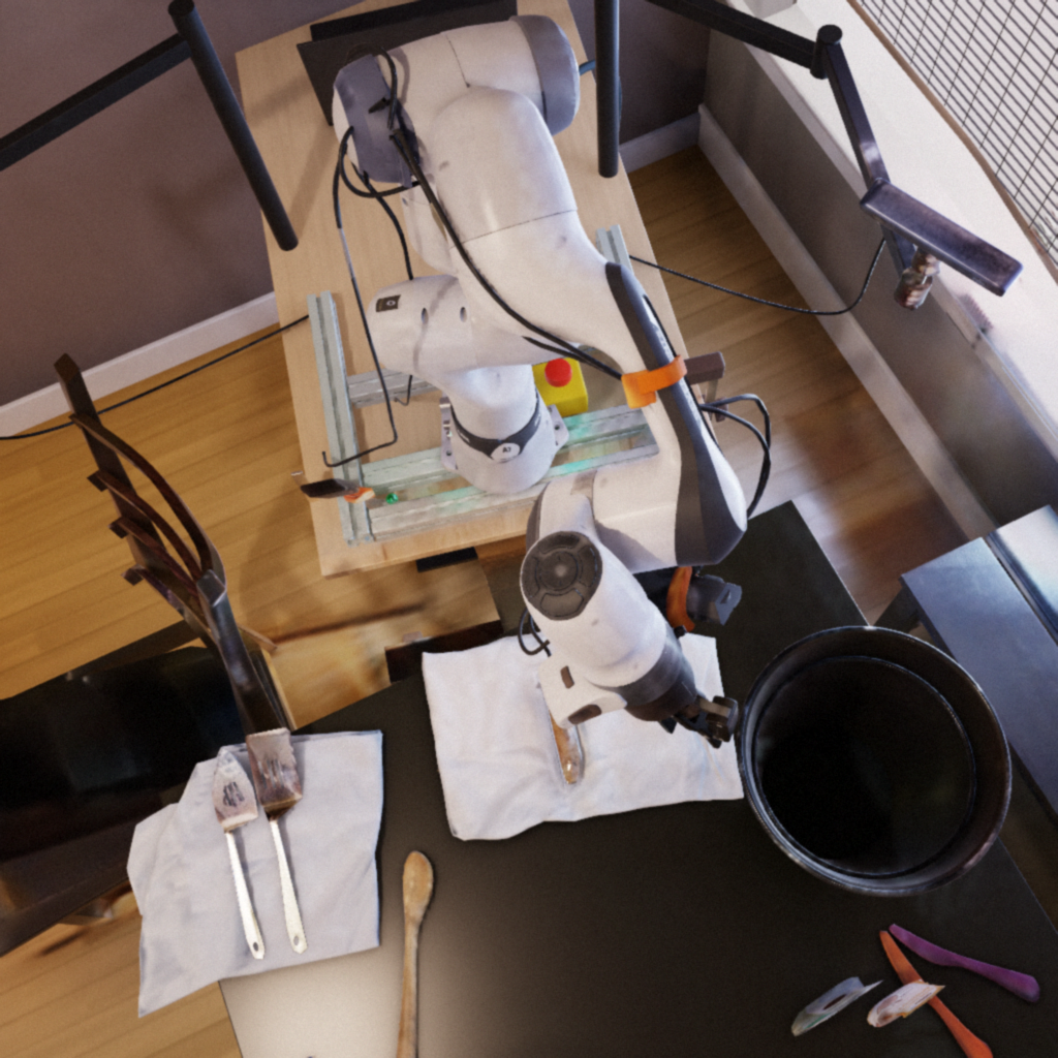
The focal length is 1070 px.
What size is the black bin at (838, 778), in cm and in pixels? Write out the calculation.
Actual span ≈ 27.5 cm
Opposite edges: (783, 852), (965, 670)
Apparent span = √((965 − 783)² + (852 − 670)²) = 257 px
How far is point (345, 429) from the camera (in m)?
1.576
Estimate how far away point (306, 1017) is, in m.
1.302
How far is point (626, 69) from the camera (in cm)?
239.1
